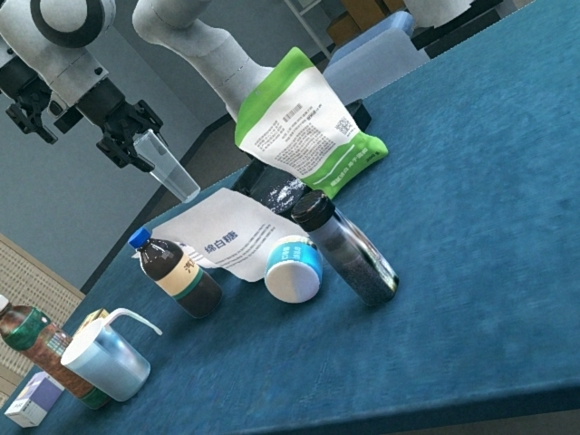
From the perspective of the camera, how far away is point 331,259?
539 mm

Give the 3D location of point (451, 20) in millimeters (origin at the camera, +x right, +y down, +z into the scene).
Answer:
(289, -352, 1006)

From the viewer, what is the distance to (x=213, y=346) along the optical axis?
729mm

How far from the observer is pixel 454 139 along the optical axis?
0.712 metres

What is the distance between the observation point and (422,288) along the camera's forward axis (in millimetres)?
535

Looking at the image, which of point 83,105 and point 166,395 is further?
point 83,105

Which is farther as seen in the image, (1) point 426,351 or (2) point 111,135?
(2) point 111,135

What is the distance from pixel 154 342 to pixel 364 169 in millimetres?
415

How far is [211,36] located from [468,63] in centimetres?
60.7

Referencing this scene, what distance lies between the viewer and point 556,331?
0.401 m

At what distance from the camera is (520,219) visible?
1.690 feet

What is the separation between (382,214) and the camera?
2.269 ft

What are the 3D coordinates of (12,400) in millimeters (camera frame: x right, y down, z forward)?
(-559, 367, 1133)

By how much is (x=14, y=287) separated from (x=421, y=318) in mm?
1395

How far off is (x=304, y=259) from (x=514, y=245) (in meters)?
0.225

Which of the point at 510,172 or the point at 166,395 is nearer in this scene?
the point at 510,172

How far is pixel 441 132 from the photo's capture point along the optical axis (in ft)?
2.453

